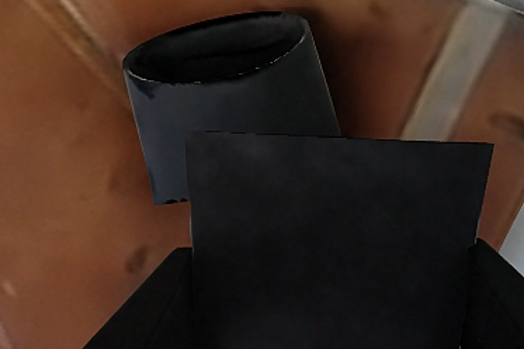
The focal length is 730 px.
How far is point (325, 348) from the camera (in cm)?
9.9
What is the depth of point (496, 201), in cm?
16.1
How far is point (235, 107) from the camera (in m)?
0.129
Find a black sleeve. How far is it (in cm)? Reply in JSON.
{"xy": [273, 216], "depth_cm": 9.9}
